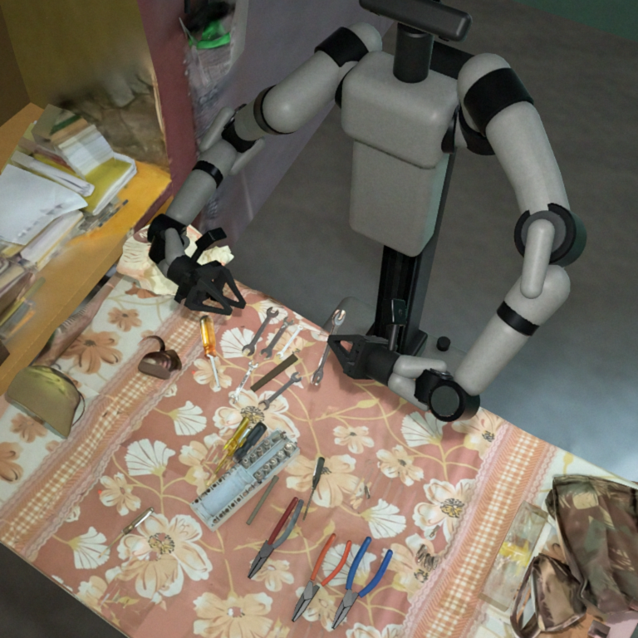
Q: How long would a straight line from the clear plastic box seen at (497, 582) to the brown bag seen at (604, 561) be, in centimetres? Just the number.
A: 17
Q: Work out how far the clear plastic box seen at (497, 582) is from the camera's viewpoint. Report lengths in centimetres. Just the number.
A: 117
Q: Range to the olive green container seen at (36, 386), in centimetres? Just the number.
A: 132
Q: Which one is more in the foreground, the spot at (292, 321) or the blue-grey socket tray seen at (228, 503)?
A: blue-grey socket tray seen at (228, 503)
